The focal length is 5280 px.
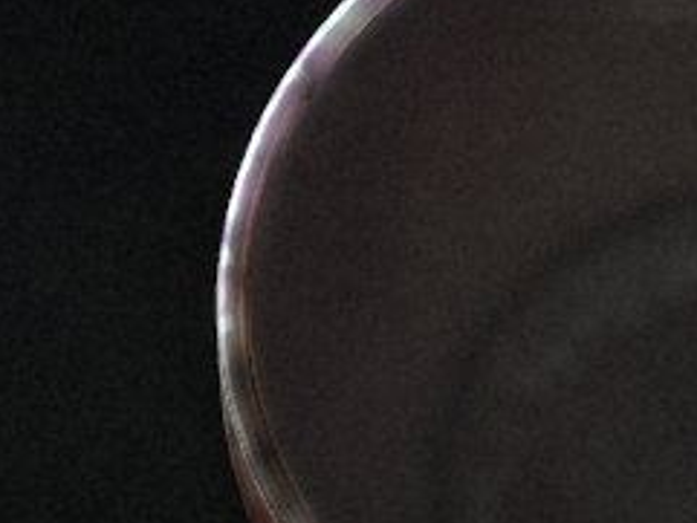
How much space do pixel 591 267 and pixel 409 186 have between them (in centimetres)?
3.5

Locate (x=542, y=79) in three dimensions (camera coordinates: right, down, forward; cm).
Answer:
(2.1, -2.0, 57.4)

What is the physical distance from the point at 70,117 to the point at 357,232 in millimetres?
60

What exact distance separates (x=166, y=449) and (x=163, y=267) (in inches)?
0.85

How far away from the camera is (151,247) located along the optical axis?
0.613m

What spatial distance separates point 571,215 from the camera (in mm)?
597

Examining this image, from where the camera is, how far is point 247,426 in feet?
1.650

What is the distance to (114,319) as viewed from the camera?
0.611 metres

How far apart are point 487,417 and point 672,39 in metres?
0.053

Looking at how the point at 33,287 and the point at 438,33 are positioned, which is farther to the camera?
the point at 33,287

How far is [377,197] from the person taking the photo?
56.9 centimetres

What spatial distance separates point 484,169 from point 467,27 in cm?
3.4

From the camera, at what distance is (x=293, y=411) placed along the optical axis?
56.4 centimetres

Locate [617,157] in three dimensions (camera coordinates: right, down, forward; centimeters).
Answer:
(3.0, -1.2, 59.2)

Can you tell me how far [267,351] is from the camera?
552 millimetres

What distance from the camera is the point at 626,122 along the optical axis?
588mm

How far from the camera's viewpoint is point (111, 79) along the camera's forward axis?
2.029 ft

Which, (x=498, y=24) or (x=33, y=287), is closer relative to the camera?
(x=498, y=24)

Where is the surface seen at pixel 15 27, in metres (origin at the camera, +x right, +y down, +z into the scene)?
(-0.039, -0.028, 0.621)

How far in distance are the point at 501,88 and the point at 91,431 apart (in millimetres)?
71
